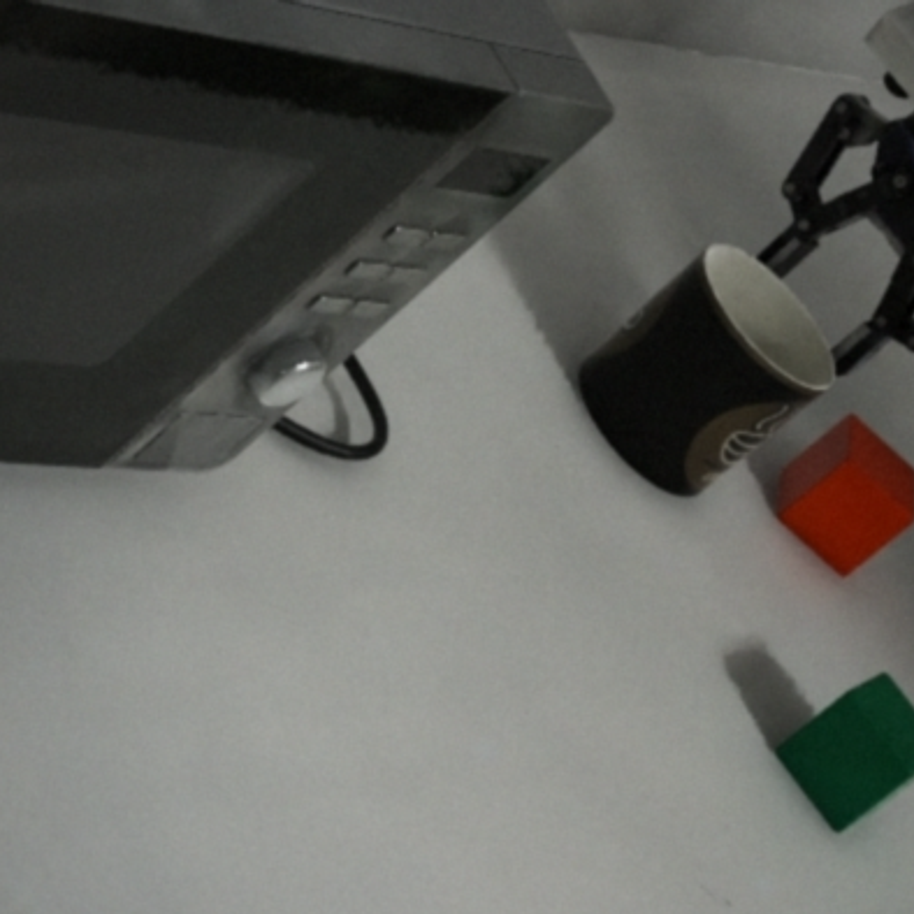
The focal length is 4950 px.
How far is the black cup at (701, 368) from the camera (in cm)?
236.7
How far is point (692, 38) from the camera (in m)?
2.79
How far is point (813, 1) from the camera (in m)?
2.83
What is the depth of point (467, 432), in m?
2.28
